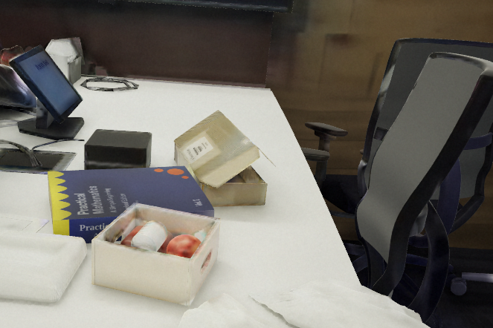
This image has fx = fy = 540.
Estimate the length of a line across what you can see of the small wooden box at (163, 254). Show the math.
Actual size ≈ 16.9 cm
Edge pixels: (91, 241), (214, 264)
Apparent size = sqrt((214 - 91)^2 + (264 - 241)^2) = 125 px
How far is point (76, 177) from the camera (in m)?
0.89
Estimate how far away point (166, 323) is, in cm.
61.1
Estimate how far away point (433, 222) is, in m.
1.20
